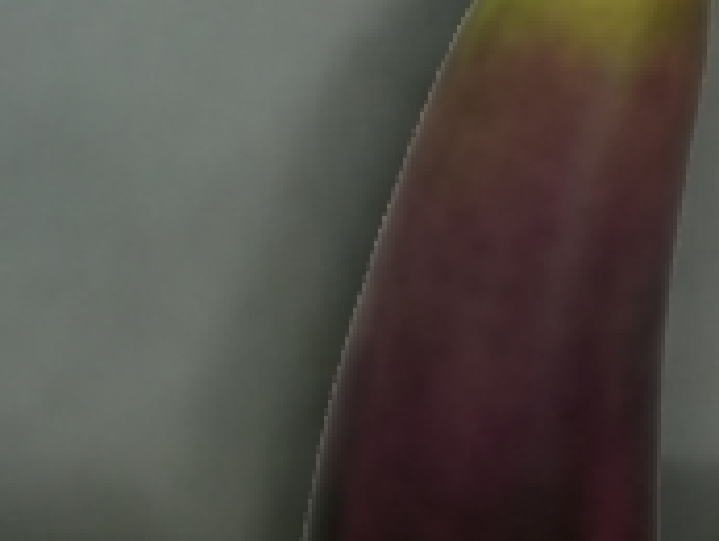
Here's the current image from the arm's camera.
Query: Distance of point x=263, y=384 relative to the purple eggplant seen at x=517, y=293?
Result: 56 mm
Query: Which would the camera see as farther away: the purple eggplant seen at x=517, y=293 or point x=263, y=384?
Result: point x=263, y=384
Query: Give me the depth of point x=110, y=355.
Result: 209 mm
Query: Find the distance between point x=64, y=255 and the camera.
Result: 207 mm
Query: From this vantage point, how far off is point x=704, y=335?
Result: 195 mm
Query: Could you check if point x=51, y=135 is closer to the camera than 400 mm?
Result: yes
